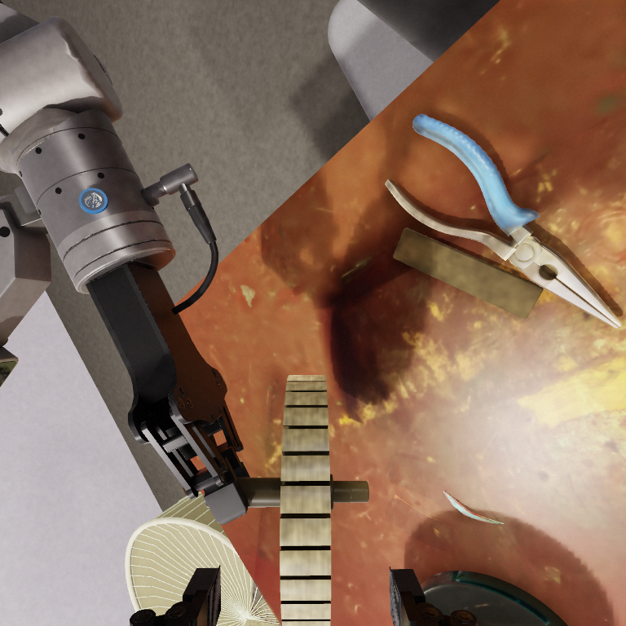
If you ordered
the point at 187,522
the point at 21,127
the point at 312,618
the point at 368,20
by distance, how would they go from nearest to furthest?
the point at 312,618
the point at 21,127
the point at 187,522
the point at 368,20

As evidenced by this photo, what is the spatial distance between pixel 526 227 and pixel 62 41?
273 millimetres

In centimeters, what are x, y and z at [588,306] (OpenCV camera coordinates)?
(15.8, -0.4, 24.7)

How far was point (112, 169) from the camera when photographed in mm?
229

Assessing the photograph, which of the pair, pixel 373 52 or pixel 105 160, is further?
pixel 373 52

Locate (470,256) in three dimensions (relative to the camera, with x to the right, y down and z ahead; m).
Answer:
(0.102, -0.037, 0.279)

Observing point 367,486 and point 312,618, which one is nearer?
point 312,618

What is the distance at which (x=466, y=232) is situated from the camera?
0.27m

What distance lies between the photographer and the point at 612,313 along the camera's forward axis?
24.3cm

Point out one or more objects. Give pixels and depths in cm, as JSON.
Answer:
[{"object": "slotted motor rotor", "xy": [311, 523], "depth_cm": 18.0}, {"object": "blue handled pliers", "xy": [524, 243], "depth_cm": 25.4}]

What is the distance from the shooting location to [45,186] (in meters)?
0.22

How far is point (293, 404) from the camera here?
212 mm

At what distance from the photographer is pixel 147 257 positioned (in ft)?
0.78

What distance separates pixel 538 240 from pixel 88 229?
0.816 feet

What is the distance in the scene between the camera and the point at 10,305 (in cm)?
24.7

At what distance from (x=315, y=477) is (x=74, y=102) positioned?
0.23m

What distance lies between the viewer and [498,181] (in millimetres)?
251

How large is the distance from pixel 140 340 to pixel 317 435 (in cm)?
10.5
